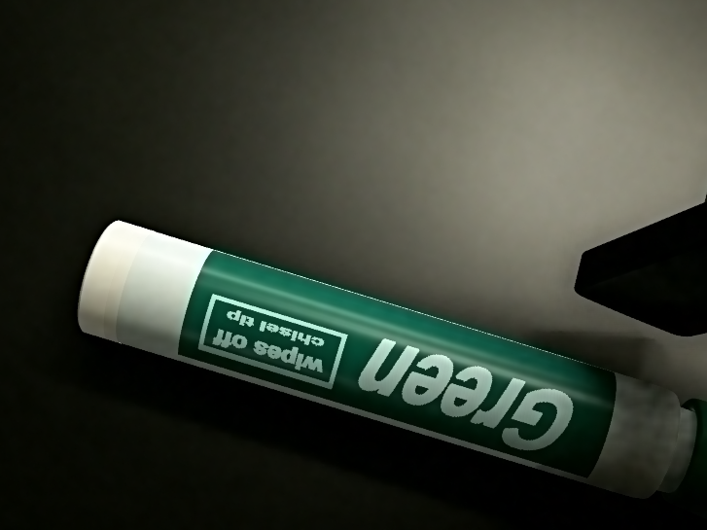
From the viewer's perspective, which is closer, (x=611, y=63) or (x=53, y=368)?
(x=53, y=368)

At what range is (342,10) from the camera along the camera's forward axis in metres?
0.196

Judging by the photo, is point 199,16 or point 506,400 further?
point 199,16

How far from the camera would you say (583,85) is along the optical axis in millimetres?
194

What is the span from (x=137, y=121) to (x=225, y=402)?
54 mm

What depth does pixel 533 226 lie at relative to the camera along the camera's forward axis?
183 mm

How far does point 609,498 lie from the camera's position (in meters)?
0.166

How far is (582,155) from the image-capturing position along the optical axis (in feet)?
0.618

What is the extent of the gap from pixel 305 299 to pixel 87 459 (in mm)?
44

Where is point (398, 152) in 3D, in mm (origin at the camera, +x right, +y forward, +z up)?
(8, 186, 20)

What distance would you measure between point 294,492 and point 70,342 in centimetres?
4.4

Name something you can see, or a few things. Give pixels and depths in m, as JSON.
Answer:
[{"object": "green marker pen", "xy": [564, 408], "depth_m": 0.152}]

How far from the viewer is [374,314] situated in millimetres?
156

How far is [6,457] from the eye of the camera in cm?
16.2

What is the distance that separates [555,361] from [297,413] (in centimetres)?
4.2

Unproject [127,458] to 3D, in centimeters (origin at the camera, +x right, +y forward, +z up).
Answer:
(-3.6, 16.3, -3.1)

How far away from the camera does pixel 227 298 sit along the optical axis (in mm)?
154
